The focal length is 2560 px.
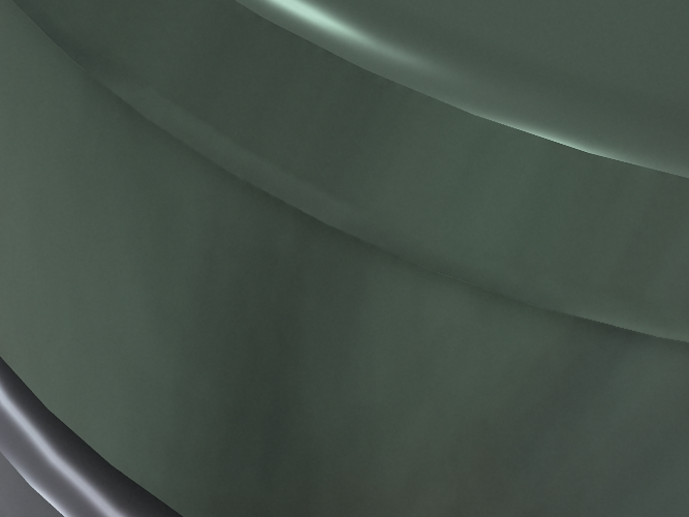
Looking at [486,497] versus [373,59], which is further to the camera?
[486,497]

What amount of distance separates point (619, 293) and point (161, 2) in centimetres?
4.5

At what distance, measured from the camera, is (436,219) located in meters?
0.213

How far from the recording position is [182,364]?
0.242 metres

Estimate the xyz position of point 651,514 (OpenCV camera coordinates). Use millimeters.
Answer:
(28, 23, 232)

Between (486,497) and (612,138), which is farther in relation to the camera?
(486,497)

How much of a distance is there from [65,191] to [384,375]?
0.121 feet

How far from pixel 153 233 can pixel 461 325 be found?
3.2 cm

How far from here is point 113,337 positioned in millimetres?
247

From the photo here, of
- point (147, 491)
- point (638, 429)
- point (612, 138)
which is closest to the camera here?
point (612, 138)

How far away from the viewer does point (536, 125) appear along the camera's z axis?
0.668 ft

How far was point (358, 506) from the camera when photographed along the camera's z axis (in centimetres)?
24.1

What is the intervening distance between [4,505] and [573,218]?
93 millimetres

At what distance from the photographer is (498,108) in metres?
0.204

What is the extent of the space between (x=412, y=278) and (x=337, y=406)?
0.064 ft

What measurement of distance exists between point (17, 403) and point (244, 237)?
0.056 m

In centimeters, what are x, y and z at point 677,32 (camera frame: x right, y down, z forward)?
(2.7, -1.8, 20.9)

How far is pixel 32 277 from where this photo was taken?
0.832 ft

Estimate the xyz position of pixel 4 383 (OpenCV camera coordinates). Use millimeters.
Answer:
(-37, 13, 274)

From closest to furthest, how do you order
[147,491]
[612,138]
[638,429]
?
[612,138] → [638,429] → [147,491]

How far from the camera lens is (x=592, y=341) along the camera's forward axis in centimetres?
21.8

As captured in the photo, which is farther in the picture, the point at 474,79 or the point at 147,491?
the point at 147,491

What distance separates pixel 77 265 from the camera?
246 mm
